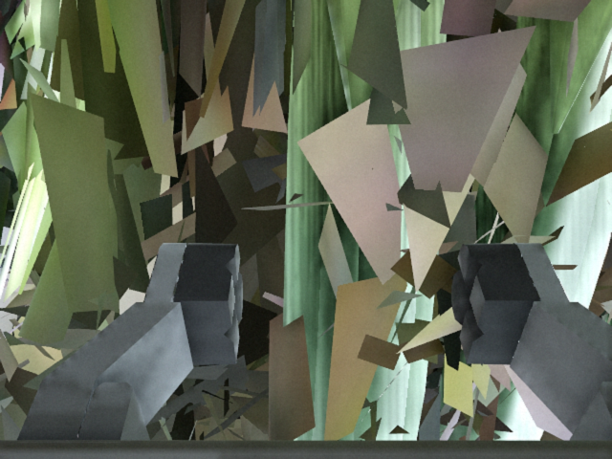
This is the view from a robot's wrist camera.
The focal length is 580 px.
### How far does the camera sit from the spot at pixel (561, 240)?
Approx. 17.3 cm.

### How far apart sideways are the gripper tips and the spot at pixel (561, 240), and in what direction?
Right: 6.8 cm.

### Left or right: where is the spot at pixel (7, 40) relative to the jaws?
Left.

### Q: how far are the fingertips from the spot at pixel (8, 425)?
Approx. 13.7 cm.

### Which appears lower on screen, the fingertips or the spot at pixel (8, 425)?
The spot at pixel (8, 425).

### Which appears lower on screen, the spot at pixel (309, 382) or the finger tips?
The spot at pixel (309, 382).

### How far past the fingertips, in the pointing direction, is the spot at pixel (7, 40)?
Approx. 9.2 cm.

